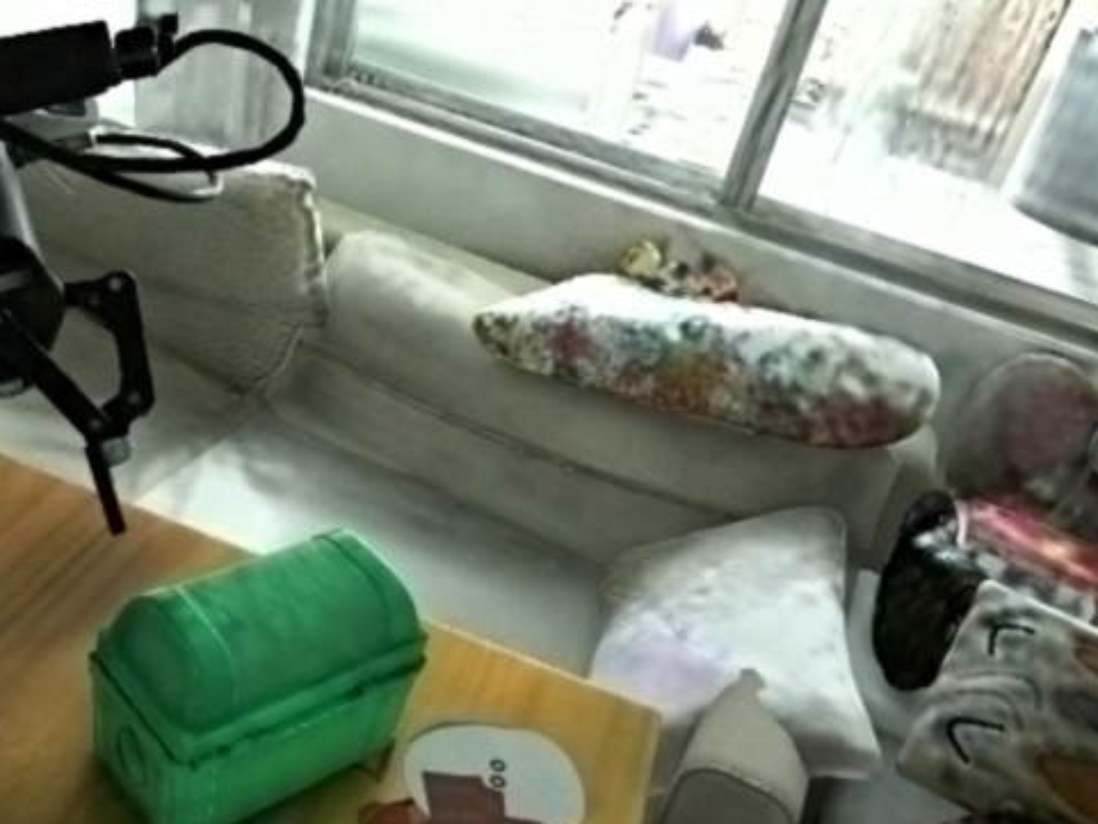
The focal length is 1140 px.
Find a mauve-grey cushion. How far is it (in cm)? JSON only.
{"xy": [1003, 437], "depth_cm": 182.3}
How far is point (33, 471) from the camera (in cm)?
70.8
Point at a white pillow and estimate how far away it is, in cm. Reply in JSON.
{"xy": [685, 640], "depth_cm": 146.3}
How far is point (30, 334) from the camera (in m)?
0.457
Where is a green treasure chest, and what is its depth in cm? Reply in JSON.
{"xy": [249, 736], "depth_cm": 47.6}
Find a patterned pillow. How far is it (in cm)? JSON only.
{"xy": [638, 364], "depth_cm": 174.1}
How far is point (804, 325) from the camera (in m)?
1.708
